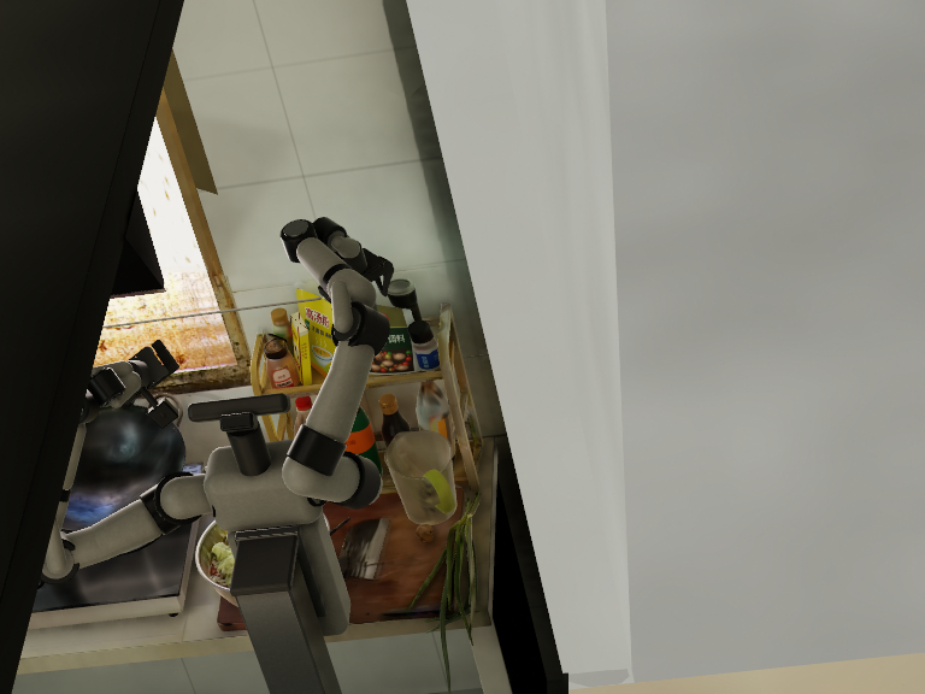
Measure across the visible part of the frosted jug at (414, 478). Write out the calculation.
Physical size ≈ 12.5 cm
Opposite edges: (392, 480), (454, 475)
Size in the image = √((454 − 392)² + (480 − 475)²) = 62 px
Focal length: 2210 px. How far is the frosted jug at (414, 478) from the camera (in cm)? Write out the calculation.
Depth = focal length × physical size ÷ size in the image = 2210 × 12.5 ÷ 62 = 445.6 cm
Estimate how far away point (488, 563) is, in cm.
442.1
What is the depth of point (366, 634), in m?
4.376
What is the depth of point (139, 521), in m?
4.033
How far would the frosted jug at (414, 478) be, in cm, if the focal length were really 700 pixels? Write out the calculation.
Depth = focal length × physical size ÷ size in the image = 700 × 12.5 ÷ 62 = 141.1 cm
